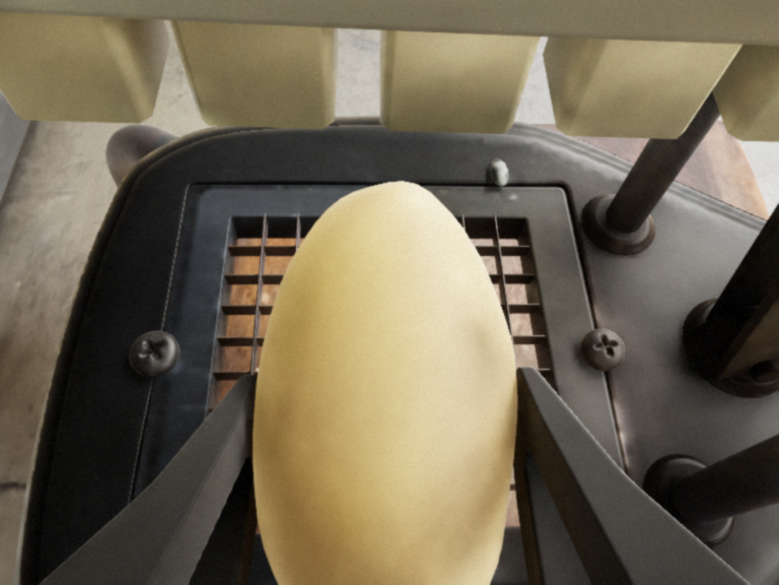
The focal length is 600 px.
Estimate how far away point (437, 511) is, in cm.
9.2
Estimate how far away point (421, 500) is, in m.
0.091
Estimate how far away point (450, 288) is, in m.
0.104
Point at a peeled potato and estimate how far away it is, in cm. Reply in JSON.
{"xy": [356, 469], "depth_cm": 9.2}
